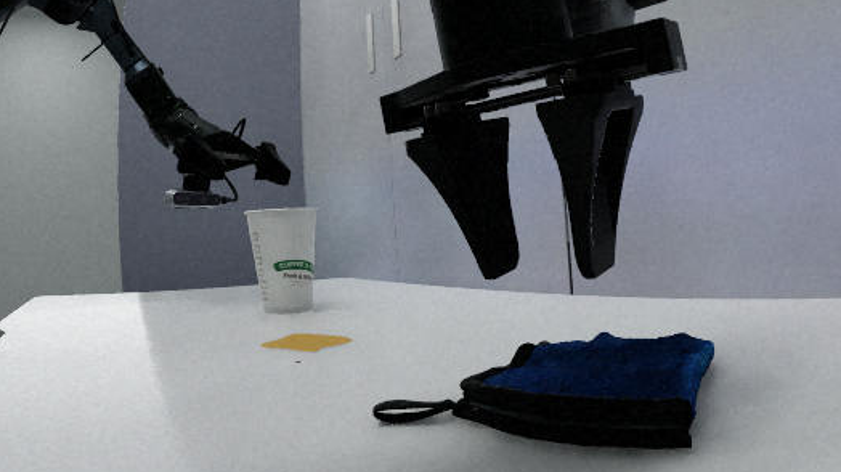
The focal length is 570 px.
Can you measure the white paper cup seen at x=288, y=256 to the blue rag seen at x=654, y=381? Round it. -> Approximately 19 inches.
Actual length of the white paper cup seen at x=288, y=256, please. Round it. -> That's around 5 inches.
Give me the range from the camera to the white paper cup seen at x=288, y=256. Round it. -> That's 24 inches.
